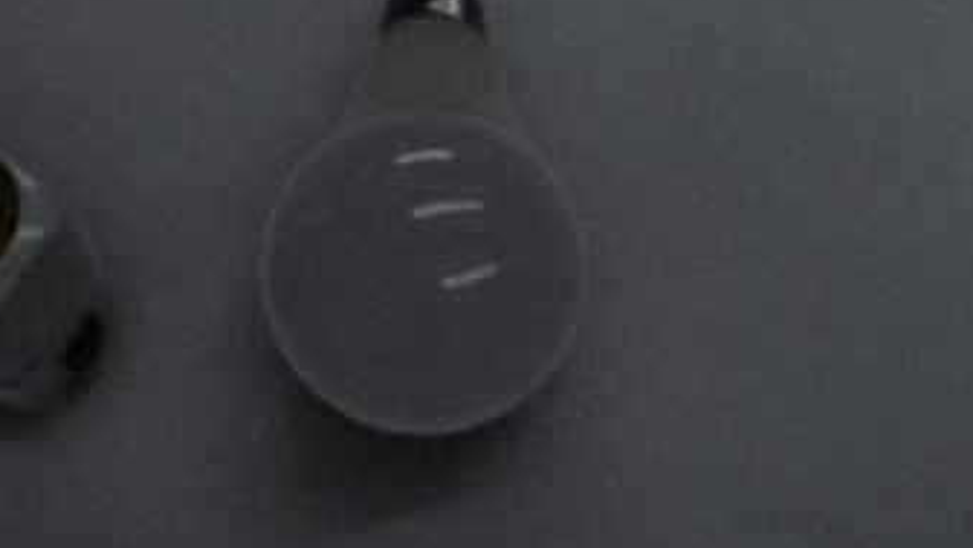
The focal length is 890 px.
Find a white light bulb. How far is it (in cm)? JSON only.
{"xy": [473, 242], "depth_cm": 13.9}
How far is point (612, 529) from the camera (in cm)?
18.4
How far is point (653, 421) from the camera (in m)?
0.195
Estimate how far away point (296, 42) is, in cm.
22.2
